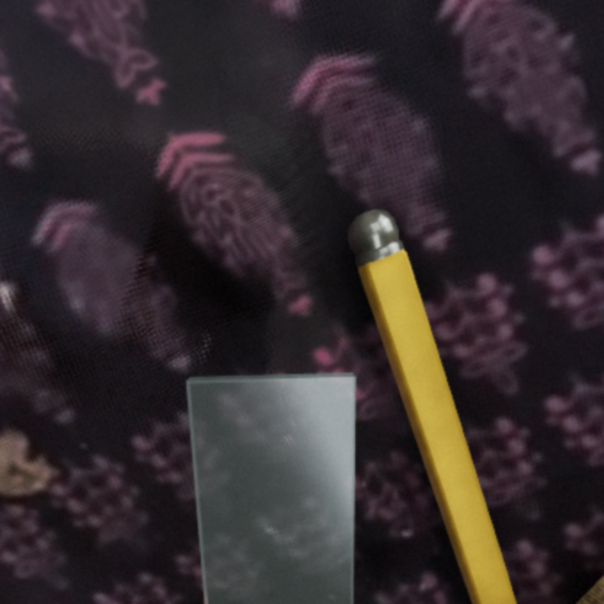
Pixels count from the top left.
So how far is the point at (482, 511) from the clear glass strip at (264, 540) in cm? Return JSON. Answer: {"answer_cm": 5}
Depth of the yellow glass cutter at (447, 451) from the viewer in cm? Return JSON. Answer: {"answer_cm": 10}
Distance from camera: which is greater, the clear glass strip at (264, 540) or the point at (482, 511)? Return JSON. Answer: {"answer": "point at (482, 511)"}
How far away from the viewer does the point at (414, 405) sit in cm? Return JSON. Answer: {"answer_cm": 10}
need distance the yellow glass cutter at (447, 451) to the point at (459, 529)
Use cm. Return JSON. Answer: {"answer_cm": 2}
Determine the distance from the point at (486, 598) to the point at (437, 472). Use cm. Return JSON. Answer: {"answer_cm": 3}
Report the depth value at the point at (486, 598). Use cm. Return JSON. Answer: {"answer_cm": 11}
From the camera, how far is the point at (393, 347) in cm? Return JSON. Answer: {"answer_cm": 10}
